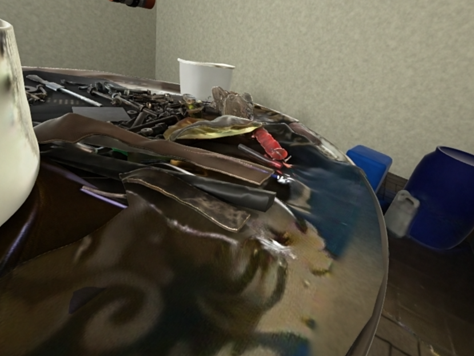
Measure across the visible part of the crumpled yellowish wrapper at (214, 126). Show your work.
Actual span ≈ 12.5 cm
Opposite edges: (166, 129), (266, 123)
Apparent span = √((266 − 166)² + (129 − 123)²) = 100 px
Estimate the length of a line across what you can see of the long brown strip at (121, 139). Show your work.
Actual span ≈ 19.5 cm
Opposite edges: (38, 124), (271, 168)
Apparent span = √((271 − 38)² + (168 − 124)²) = 237 px
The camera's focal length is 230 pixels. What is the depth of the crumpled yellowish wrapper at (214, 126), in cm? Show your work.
Distance from the camera = focal length × actual span / apparent span = 230 × 12.5 / 100 = 28.8 cm
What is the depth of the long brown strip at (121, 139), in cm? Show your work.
Distance from the camera = focal length × actual span / apparent span = 230 × 19.5 / 237 = 18.9 cm
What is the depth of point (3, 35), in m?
0.10
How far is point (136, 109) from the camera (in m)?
0.35
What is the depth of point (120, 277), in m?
0.12
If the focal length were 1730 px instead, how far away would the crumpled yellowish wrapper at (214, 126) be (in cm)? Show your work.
Distance from the camera = focal length × actual span / apparent span = 1730 × 12.5 / 100 = 216.2 cm
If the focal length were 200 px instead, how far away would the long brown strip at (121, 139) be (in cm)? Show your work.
Distance from the camera = focal length × actual span / apparent span = 200 × 19.5 / 237 = 16.5 cm
